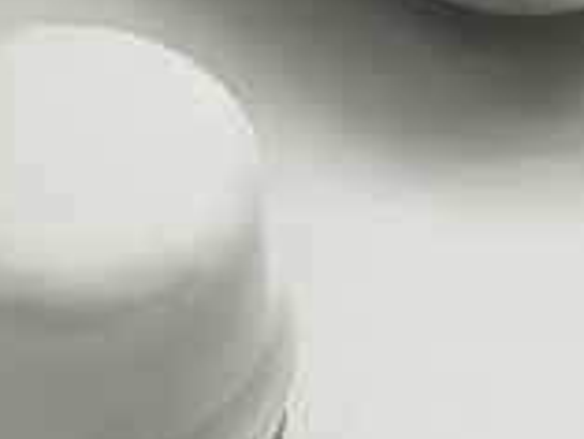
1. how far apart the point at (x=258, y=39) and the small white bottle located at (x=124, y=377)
0.129 meters
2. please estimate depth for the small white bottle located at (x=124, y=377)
0.121 meters
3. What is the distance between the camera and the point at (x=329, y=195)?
0.225 meters
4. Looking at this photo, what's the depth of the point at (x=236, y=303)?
0.126 meters
